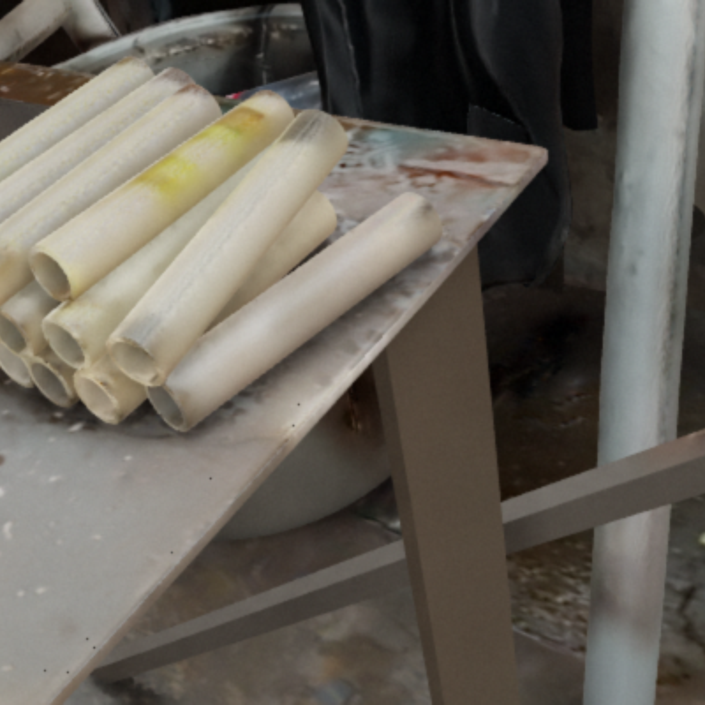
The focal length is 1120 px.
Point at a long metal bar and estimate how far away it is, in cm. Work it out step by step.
Location: (681, 466)
Opposite edges: (638, 453), (656, 507)
Size in the image = sqrt((656 - 638)**2 + (507 - 453)**2) = 57 px
Physical size ~ 3.4 cm
Distance = focal length * physical size / size in the image = 1120 * 3.4 / 57 = 66.8 cm
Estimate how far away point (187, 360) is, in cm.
37.3
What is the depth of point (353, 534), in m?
1.34
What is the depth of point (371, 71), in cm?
102.6
